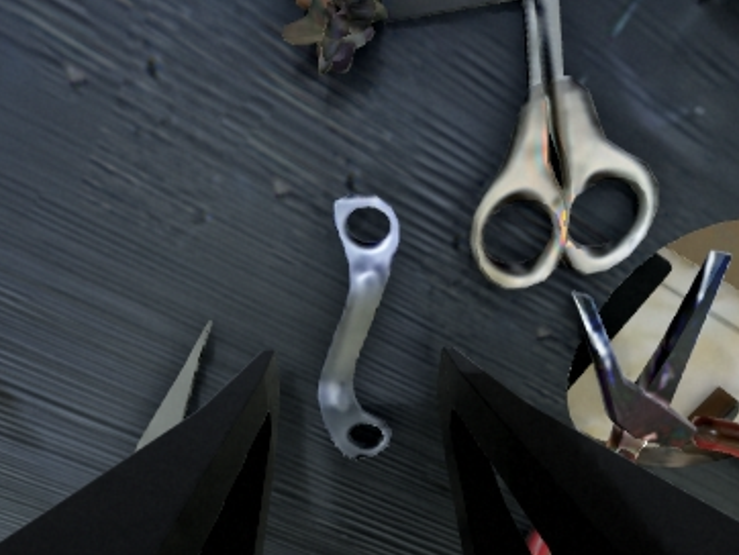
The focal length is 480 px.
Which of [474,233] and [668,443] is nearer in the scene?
[474,233]

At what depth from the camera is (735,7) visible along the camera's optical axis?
10.8 cm

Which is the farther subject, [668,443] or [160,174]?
[668,443]

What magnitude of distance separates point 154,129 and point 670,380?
0.147m

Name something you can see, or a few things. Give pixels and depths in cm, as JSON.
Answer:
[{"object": "cream handled scissors", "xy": [593, 160], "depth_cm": 11.3}]

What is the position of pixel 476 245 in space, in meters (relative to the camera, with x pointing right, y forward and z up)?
(0.026, 0.118, 0.007)

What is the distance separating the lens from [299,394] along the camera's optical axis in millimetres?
135

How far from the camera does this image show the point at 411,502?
0.152 meters

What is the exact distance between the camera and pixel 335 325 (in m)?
0.129

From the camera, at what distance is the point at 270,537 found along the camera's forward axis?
15.4 centimetres

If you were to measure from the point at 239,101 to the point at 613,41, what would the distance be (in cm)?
8.3

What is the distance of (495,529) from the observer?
9.1 cm

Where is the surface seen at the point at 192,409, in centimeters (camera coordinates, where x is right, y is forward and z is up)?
(-5.1, 13.5, -3.8)

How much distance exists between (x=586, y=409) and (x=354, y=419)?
15.40 inches

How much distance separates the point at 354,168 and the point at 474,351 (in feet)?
0.198

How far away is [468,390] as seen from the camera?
0.295 feet

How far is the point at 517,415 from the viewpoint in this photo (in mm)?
76

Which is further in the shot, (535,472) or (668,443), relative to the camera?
(668,443)
